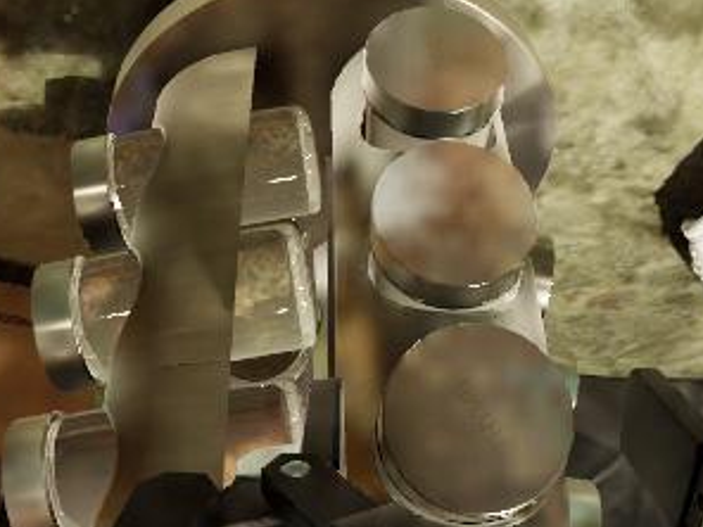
<question>Judging from the image, how far is the surface at [457, 383] from the surface at [575, 290]? A rough figure will do. Tell me briefly.</question>
<answer>They're about 0.32 metres apart.</answer>
<question>In this picture, how far from the camera is the surface at [172, 155]? A rough figure will do. Tell me briefly.</question>
<answer>Looks like 0.23 metres.</answer>
<question>Of the jar @ [81, 442] and the surface at [457, 383], which lies nearer to the camera? Tell me briefly.</question>
<answer>The nearer one is the surface at [457, 383].</answer>
<question>Tell me how far into the scene the surface at [575, 290] sits, measured from the camera. A rough figure will do. Tell me briefly.</question>
<answer>Close to 0.45 metres.</answer>
<question>Report the depth value at the surface at [426, 3]. A rough figure will do. Tell me briefly.</question>
<answer>That's 0.25 metres.</answer>
